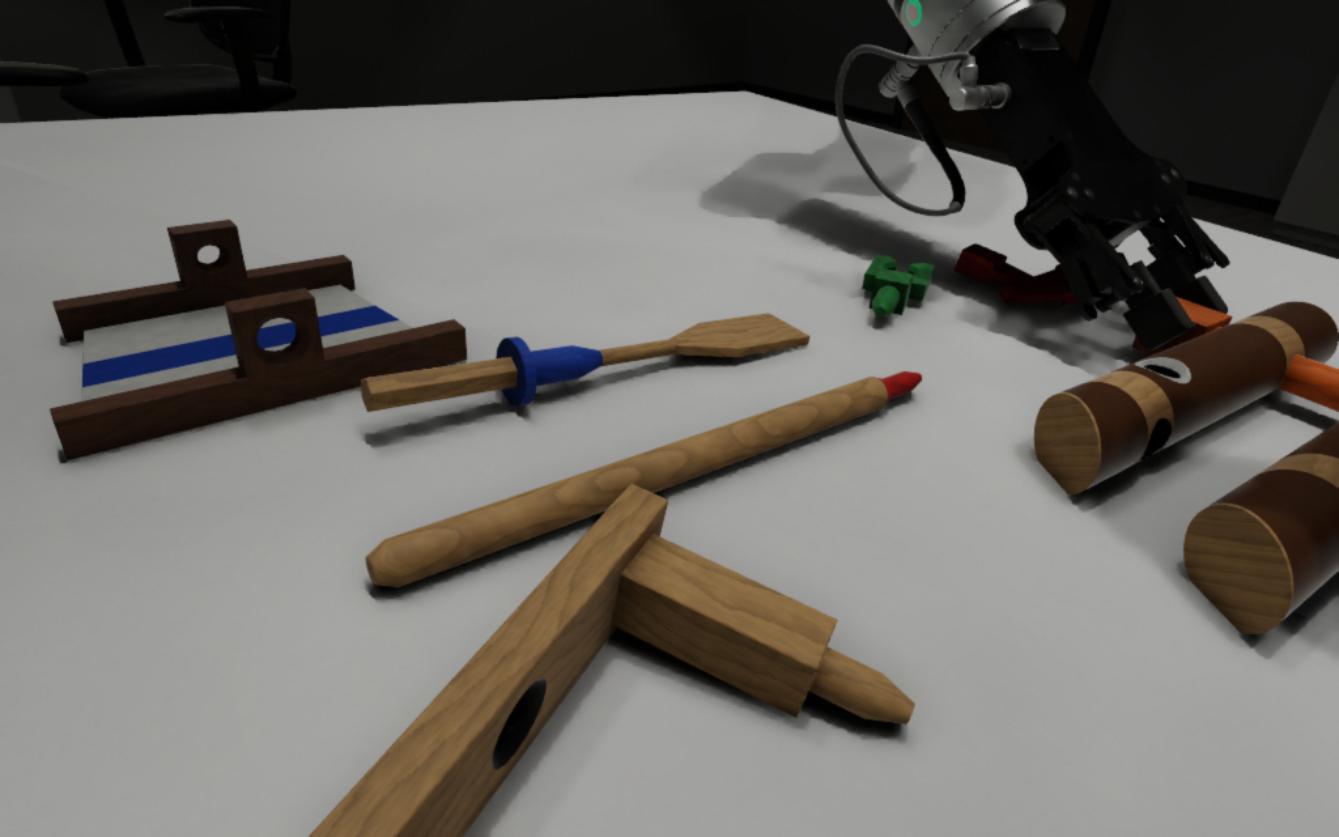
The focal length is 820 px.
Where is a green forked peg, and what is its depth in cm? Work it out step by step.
Location: (915, 281)
Edges: (863, 282), (925, 294)
Size in the image = √((925 - 863)² + (294 - 282)²) = 63 px
True size ≈ 2.8 cm
Depth = focal length · true size / size in the image = 820 · 2.8 / 63 = 36.4 cm
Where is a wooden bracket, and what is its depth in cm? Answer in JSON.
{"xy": [723, 623], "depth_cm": 17.0}
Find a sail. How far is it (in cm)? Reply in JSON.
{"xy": [226, 322], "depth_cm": 31.0}
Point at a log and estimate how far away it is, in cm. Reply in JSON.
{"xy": [1072, 445], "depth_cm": 25.0}
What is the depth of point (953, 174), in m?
0.40
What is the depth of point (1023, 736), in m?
0.17
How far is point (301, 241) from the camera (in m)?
0.40
